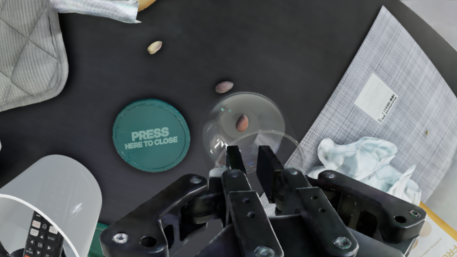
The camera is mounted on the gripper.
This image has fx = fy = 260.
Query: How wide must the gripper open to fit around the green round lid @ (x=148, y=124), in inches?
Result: approx. 3.4 in
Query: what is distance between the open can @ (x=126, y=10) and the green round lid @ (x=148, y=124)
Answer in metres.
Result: approx. 0.132 m
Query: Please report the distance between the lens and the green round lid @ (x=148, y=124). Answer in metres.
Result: approx. 0.280 m
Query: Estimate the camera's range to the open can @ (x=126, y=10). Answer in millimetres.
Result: approx. 180 mm
